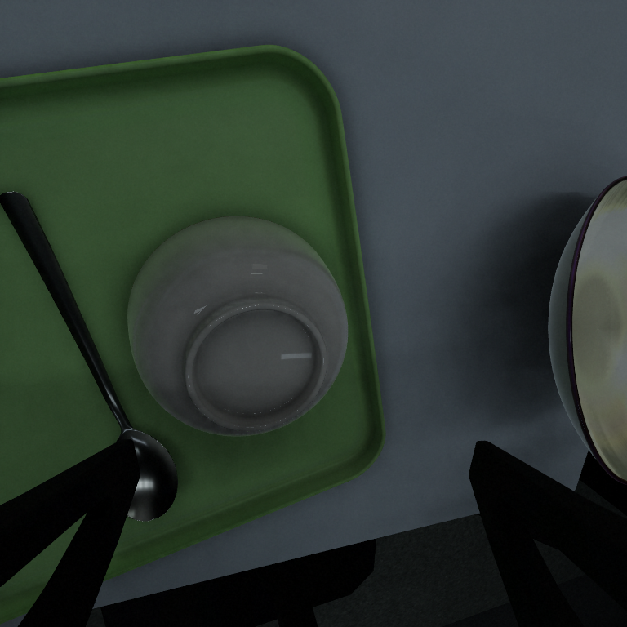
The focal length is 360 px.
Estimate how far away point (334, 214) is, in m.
0.206
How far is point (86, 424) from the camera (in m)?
0.202
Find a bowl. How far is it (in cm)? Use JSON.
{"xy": [246, 306], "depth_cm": 13.8}
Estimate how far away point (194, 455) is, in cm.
22.9
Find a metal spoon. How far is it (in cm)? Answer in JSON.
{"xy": [158, 480], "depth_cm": 21.7}
